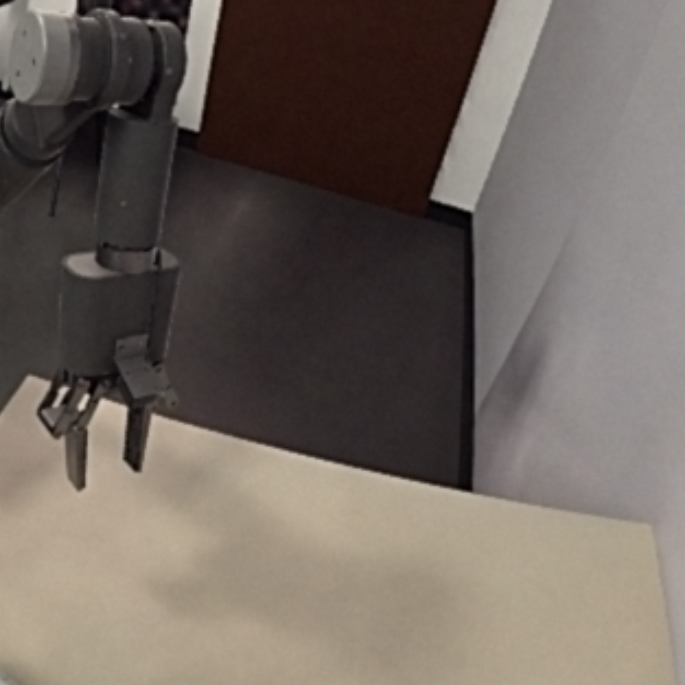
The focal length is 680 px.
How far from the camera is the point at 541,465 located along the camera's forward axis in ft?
4.213

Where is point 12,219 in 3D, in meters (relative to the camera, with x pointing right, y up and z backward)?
(-1.179, 0.415, -2.179)

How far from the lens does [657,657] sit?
660 millimetres

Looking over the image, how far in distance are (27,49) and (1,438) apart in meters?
0.481

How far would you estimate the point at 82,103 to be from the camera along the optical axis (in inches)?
14.87

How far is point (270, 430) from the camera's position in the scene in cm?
180.7

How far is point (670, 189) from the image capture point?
1.011m

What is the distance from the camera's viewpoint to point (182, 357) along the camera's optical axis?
1.921 meters

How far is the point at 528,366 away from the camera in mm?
1549

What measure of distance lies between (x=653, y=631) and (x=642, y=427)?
32.8 centimetres

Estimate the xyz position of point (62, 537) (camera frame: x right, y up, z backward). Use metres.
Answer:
(-0.274, -0.198, -0.613)

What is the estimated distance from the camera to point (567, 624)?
0.677 metres

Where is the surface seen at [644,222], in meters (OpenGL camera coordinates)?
(0.532, 0.201, -1.093)

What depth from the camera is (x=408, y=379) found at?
2.097 meters
